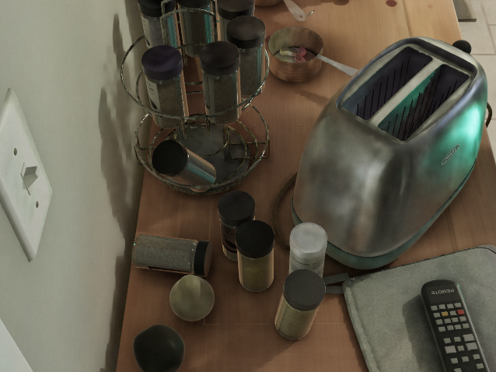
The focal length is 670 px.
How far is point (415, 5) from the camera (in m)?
1.145
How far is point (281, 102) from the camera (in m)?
1.013
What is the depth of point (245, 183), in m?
0.920
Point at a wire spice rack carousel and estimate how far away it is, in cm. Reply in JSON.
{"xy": [221, 141], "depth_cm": 95.6}
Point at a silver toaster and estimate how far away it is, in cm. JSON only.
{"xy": [387, 158], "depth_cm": 70.5}
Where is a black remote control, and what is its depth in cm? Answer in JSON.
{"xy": [455, 346], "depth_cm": 72.9}
